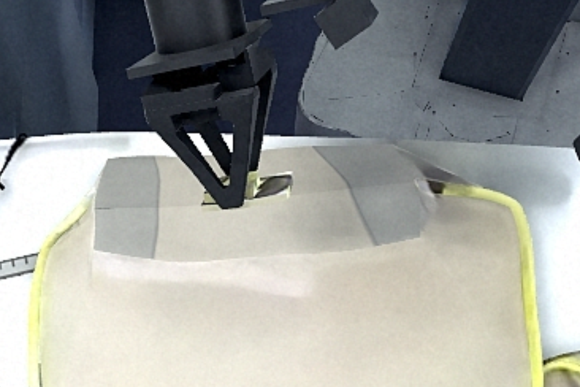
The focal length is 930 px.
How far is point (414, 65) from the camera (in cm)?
137.4
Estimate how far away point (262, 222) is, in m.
0.721
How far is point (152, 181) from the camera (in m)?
0.762
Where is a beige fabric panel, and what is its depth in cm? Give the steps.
Location: (393, 371)
Opposite edges: (28, 345), (537, 310)
Span in pixels = sqrt((537 - 28)^2 + (345 - 310)^2) = 510 px
Actual span: about 39.8 cm
Distance = focal length * actual span / span in pixels = 930 * 39.8 / 510 = 72.6 cm
